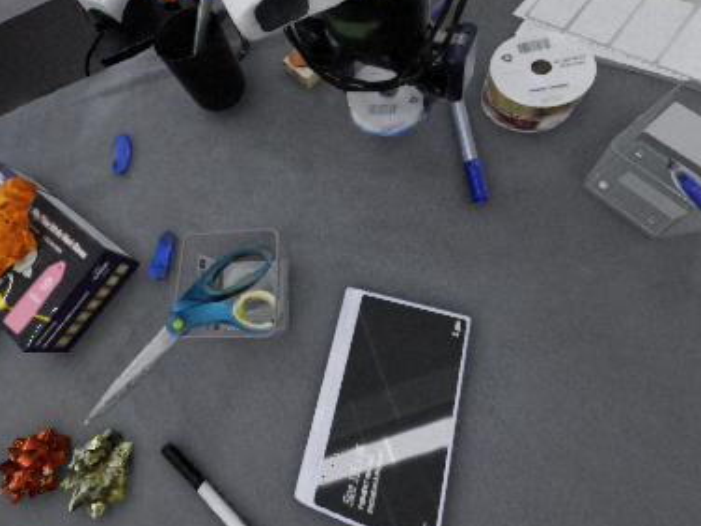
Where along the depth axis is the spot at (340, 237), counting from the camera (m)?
approximately 0.401 meters

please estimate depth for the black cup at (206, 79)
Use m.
approximately 0.389 meters

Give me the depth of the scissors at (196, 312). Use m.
approximately 0.316 meters

